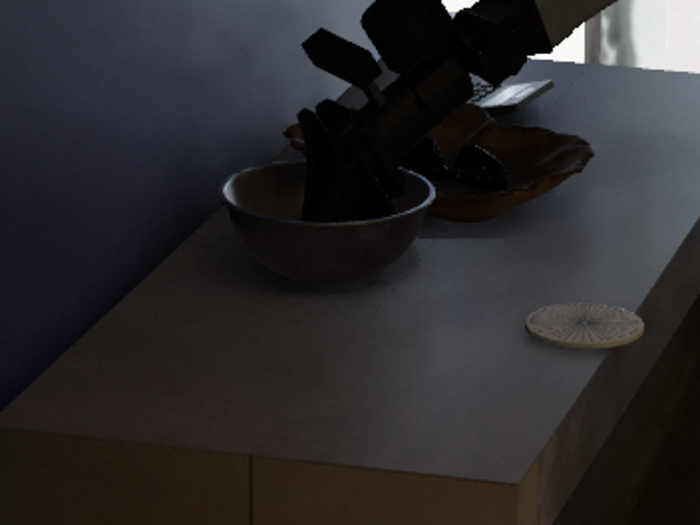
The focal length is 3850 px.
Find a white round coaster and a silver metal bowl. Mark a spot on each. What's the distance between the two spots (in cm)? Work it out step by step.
White round coaster: pixel (583, 319), depth ≈ 338.6 cm
Silver metal bowl: pixel (350, 253), depth ≈ 342.1 cm
Offset across the image ≈ 21.6 cm
Depth offset = 342.1 − 338.6 = 3.5 cm
Total distance = √(offset across the image² + depth offset²) = √(21.6² + 3.5²) = 21.9 cm
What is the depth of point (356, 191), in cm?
346.6
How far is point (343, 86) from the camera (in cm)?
420.3
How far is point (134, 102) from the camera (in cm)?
346.0
